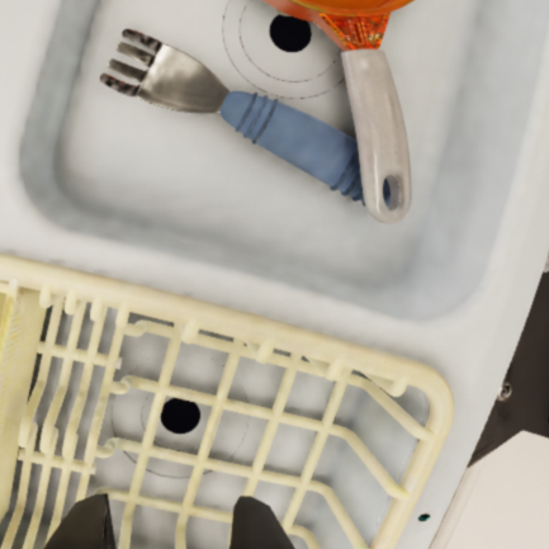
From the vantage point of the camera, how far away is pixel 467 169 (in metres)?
0.24

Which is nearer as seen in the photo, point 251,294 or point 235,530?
point 235,530

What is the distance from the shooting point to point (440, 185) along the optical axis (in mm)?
257

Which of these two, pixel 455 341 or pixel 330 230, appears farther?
pixel 330 230

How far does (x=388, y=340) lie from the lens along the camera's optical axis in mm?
208

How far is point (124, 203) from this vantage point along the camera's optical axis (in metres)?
0.24

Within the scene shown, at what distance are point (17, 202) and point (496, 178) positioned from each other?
0.17 meters

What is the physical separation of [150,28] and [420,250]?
0.15m

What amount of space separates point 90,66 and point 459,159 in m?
0.16

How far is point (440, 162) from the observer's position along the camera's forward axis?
0.855 feet

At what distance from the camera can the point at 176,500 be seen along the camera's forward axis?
25.5cm

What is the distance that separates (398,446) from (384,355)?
0.05 meters

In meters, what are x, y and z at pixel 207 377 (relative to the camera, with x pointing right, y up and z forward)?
(-0.029, -0.044, 0.251)

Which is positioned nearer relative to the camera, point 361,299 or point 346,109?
point 361,299

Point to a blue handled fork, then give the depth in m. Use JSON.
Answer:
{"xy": [288, 126], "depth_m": 0.233}

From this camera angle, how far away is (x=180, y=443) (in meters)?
0.25

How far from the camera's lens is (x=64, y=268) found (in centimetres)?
17.8

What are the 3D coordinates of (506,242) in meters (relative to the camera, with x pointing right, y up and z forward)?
(0.086, 0.014, 0.212)
